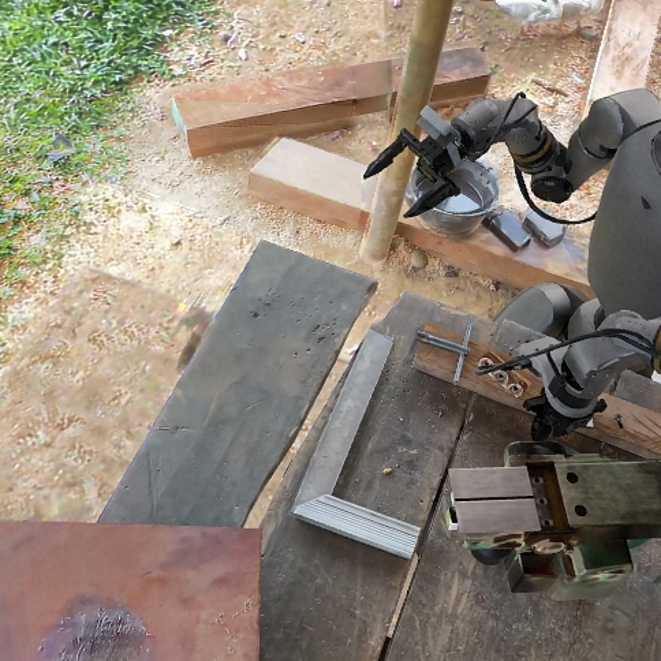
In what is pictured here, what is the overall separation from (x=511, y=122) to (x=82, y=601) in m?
0.828

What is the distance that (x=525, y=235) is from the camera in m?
2.538

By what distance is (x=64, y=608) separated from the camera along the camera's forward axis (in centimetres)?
108.9

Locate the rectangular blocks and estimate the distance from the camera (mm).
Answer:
(510,238), 2533 mm

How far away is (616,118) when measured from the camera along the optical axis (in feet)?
4.380

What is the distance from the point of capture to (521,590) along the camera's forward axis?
44.86 inches

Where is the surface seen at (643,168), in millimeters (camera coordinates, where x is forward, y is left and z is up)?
(1294, -399, 206)

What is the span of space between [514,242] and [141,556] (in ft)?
5.292

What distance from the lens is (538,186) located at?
1.515 metres

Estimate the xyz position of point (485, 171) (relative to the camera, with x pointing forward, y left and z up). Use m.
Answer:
(2.571, -0.390, 0.400)

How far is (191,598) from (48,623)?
0.148 metres

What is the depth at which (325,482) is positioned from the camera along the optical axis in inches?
50.27

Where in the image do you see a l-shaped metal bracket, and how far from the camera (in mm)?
[327,512], 1246 mm

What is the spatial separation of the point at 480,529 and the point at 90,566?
42.1 cm

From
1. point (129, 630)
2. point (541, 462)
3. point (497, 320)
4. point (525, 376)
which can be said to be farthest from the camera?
point (497, 320)

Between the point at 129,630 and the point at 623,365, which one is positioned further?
the point at 623,365

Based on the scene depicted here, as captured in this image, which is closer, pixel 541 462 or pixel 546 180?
pixel 541 462

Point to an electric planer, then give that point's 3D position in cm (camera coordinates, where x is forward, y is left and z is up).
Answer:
(536, 507), at (112.8, -22.7, -19.5)

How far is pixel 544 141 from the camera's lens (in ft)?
4.766

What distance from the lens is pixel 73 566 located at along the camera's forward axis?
111.7 cm
